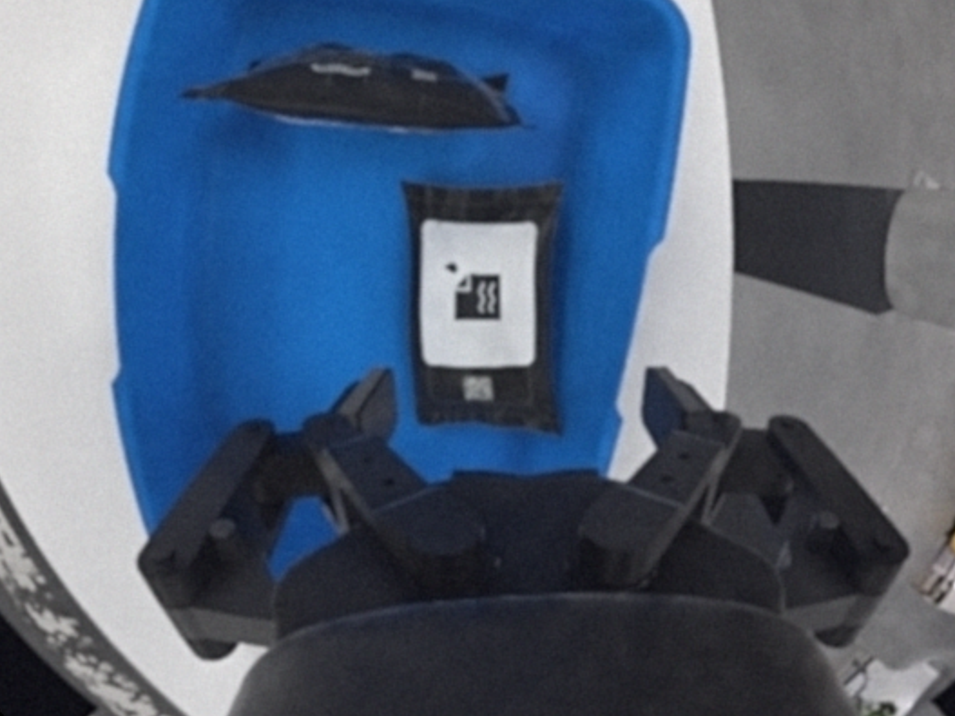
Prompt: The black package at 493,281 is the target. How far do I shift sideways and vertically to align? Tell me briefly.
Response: Translate 1.1 cm to the left and 2.5 cm up.

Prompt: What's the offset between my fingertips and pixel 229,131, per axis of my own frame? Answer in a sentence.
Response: Head 14.8 cm to the left, 10.7 cm up and 6.1 cm forward.

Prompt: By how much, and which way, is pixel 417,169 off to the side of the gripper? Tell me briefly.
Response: My estimate is 5.1 cm to the left.

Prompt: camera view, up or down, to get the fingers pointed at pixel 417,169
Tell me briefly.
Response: Head up to aim at pixel 417,169.

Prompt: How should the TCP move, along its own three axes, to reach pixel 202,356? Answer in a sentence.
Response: The gripper should go 17.3 cm to the left, 1.0 cm down and 5.0 cm forward.

